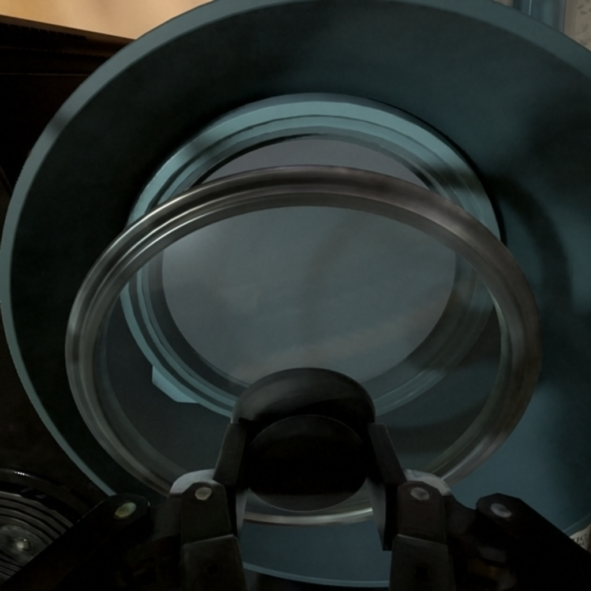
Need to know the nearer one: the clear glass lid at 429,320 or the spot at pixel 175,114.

the clear glass lid at 429,320

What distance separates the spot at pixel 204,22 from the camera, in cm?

about 12.8 cm

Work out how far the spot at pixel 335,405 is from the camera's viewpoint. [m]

about 0.150 m

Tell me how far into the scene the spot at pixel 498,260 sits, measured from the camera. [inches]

about 5.6 in

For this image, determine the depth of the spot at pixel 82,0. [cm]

about 99.1 cm

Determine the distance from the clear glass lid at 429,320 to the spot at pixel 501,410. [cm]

about 6.5 cm

